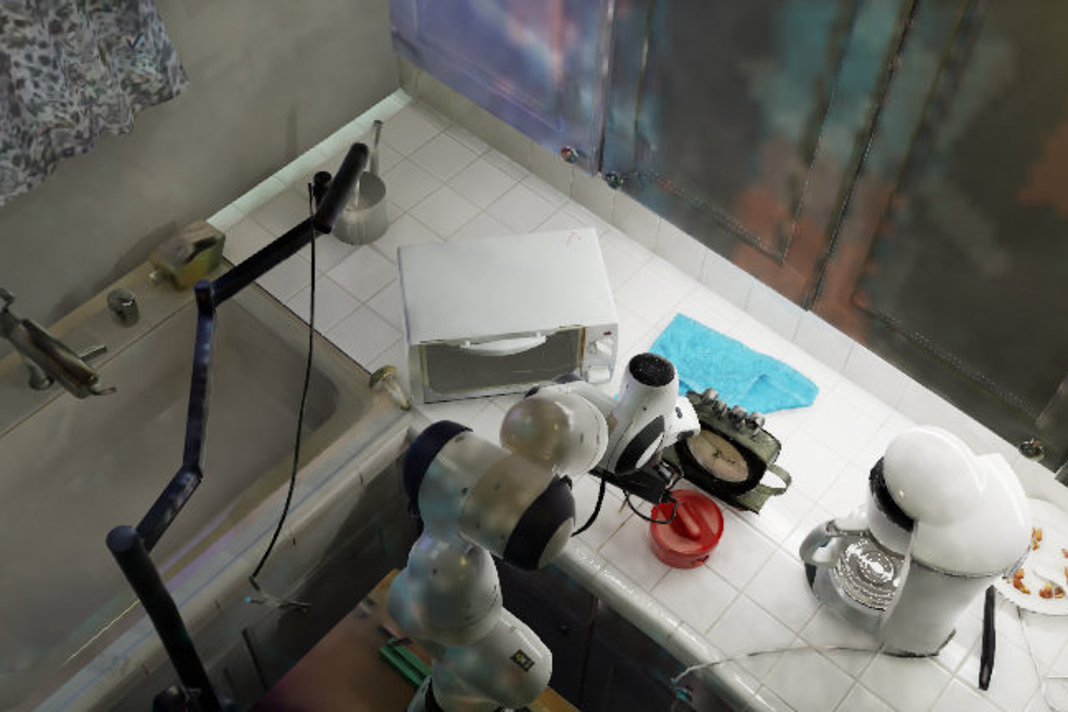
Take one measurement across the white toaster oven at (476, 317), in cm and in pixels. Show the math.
Real size ≈ 36.0 cm
Opposite edges: (402, 326), (612, 302)
Size in pixels = √((612 - 402)² + (326 - 302)²) = 211 px
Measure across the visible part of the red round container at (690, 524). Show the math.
Real size ≈ 13.2 cm
Opposite edges: (663, 563), (710, 498)
Size in pixels = √((710 - 663)² + (563 - 498)²) = 80 px
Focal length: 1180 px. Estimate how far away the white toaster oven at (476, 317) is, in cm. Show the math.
Distance from the camera = focal length · real size / size in pixels = 1180 · 36.0 / 211 = 201.3 cm
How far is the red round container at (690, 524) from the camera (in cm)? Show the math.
Distance from the camera = focal length · real size / size in pixels = 1180 · 13.2 / 80 = 194.7 cm
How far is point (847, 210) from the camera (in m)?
1.481
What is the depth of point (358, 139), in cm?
250.9
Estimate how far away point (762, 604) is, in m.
1.910
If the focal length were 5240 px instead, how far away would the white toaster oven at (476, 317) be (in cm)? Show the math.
Distance from the camera = focal length · real size / size in pixels = 5240 · 36.0 / 211 = 894.0 cm
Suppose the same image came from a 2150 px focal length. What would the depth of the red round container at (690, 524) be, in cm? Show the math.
Distance from the camera = focal length · real size / size in pixels = 2150 · 13.2 / 80 = 354.8 cm
